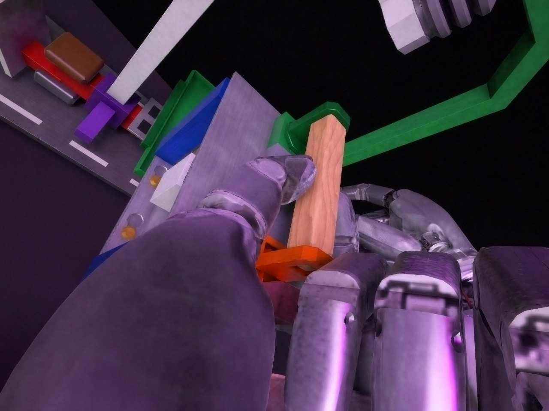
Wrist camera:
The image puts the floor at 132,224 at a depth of 200 mm.
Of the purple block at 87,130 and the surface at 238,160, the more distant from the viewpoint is the purple block at 87,130.
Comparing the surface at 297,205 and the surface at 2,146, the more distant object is the surface at 2,146.
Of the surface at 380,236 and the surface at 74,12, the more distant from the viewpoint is the surface at 74,12.
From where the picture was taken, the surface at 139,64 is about 220 mm away.
